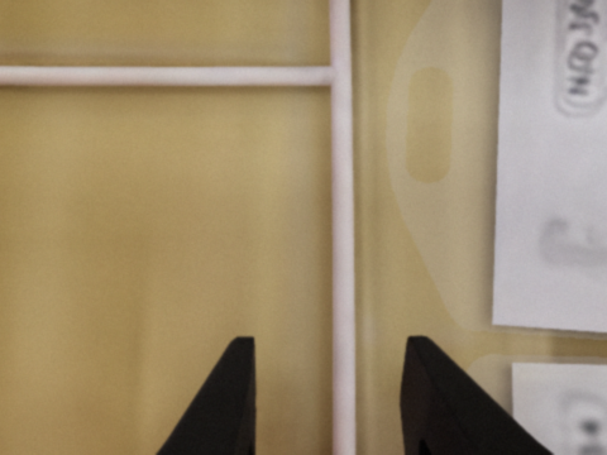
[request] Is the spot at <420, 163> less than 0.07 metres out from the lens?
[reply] Nope
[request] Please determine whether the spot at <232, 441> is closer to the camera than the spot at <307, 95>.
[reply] Yep
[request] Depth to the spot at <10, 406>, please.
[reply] Roughly 0.137 metres
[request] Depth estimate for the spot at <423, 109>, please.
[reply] Roughly 0.148 metres
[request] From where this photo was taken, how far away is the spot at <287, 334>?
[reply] Roughly 0.140 metres
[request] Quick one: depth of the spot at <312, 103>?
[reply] Roughly 0.147 metres
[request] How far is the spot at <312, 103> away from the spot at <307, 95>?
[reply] Roughly 0.002 metres
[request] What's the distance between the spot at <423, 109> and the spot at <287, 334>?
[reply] Roughly 0.054 metres
